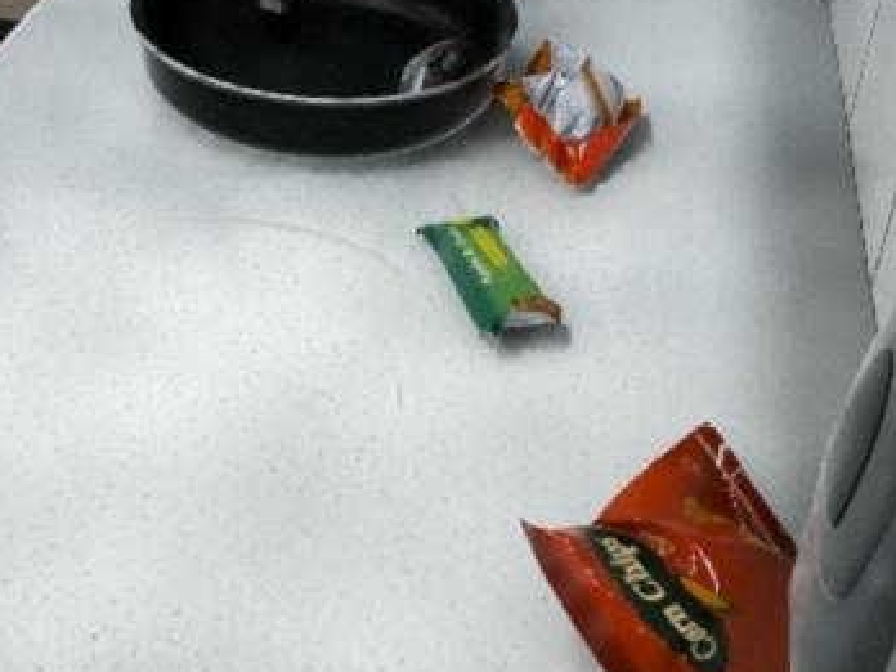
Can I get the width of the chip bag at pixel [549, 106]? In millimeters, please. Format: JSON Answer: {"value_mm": 78}
